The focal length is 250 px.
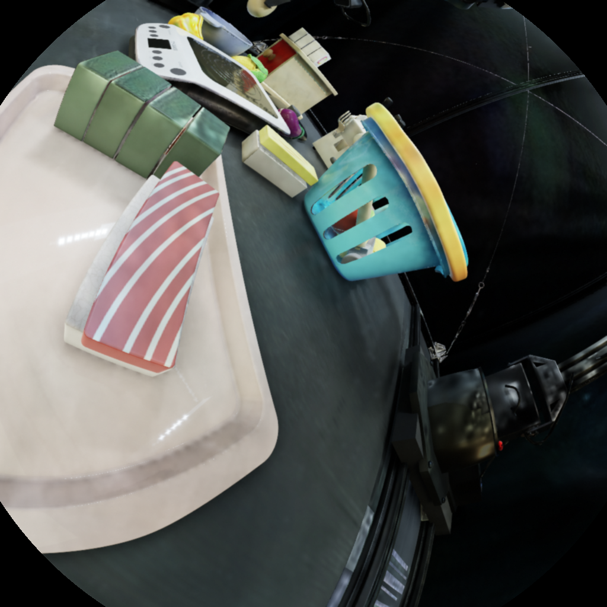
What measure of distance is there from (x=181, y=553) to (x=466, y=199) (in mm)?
752

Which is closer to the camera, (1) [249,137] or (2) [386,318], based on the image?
(1) [249,137]

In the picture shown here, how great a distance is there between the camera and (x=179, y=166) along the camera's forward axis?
3.14 inches

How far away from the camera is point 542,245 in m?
0.447

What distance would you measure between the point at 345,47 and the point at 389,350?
853 mm

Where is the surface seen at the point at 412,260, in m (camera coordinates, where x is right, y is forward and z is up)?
(0.101, 0.212, 0.040)

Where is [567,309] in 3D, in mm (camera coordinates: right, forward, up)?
(741, 418, -17)

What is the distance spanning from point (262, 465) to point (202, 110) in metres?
0.185

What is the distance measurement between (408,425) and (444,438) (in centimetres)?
6.2

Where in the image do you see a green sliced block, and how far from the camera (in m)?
(143, 143), 0.083 m

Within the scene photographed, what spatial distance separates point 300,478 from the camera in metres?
0.117

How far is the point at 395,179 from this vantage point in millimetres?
189

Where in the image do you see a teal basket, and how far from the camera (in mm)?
(444, 239), 166 mm

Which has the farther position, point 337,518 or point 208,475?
point 337,518

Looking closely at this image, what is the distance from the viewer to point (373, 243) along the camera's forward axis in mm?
300

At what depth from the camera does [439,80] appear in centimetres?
41.2

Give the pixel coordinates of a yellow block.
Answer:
(302, 166)

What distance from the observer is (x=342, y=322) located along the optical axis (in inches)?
9.22

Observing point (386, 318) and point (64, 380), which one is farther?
point (386, 318)

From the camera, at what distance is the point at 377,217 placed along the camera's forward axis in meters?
0.211
